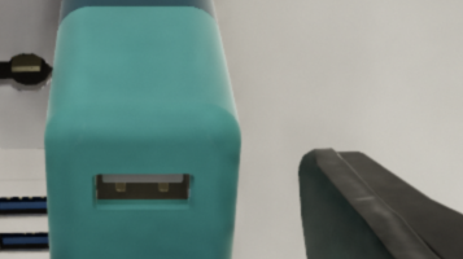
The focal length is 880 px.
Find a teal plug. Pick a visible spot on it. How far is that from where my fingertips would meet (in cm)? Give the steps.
Where the fingertips would meet: pixel (127, 236), depth ~ 13.5 cm
Teal plug: pixel (179, 127), depth ~ 11.4 cm
Forward = object depth - fingertip depth = 11.4 - 13.5 = -2.1 cm
Right of the fingertips ~ 0.7 cm
Down from the fingertips ~ -2.0 cm
Distance = sqrt(forward**2 + right**2 + down**2) = sqrt((-2.1)**2 + 0.7**2 + (-2.0)**2) = 3.0 cm
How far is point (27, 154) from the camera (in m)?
0.17
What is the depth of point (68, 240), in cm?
12.2
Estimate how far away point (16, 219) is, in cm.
17.9
